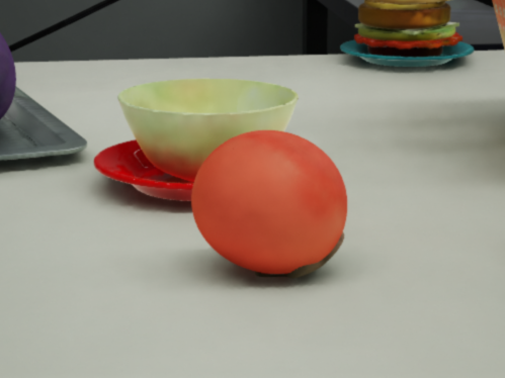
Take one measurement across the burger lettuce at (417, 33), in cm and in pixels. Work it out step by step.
Physical span ≈ 6.7 cm
Opposite edges: (361, 35), (454, 33)
Span in pixels = √((454 − 361)² + (35 − 33)²) = 93 px
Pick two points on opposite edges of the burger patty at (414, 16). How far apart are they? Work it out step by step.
Physical span ≈ 6.7 cm
Opposite edges: (358, 16), (450, 16)
Span in pixels = 450 − 358 = 92 px
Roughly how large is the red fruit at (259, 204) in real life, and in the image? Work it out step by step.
Physical span ≈ 5.4 cm
Opposite edges: (191, 204), (347, 204)
Span in pixels = 347 − 191 = 156 px
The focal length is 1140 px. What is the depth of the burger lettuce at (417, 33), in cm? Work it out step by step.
Depth = focal length × physical span ÷ span in pixels = 1140 × 6.7 ÷ 93 = 82.1 cm
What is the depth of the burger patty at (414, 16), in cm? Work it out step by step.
Depth = focal length × physical span ÷ span in pixels = 1140 × 6.7 ÷ 92 = 83.0 cm
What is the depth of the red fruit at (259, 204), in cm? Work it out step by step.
Depth = focal length × physical span ÷ span in pixels = 1140 × 5.4 ÷ 156 = 39.5 cm
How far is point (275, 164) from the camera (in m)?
0.38
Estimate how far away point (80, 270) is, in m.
0.42
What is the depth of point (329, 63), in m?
0.85
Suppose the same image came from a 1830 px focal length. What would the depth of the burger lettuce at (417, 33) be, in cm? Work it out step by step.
Depth = focal length × physical span ÷ span in pixels = 1830 × 6.7 ÷ 93 = 131.8 cm
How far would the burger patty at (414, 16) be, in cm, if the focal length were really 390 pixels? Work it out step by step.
Depth = focal length × physical span ÷ span in pixels = 390 × 6.7 ÷ 92 = 28.4 cm
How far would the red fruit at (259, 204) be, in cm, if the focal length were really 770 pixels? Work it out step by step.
Depth = focal length × physical span ÷ span in pixels = 770 × 5.4 ÷ 156 = 26.7 cm
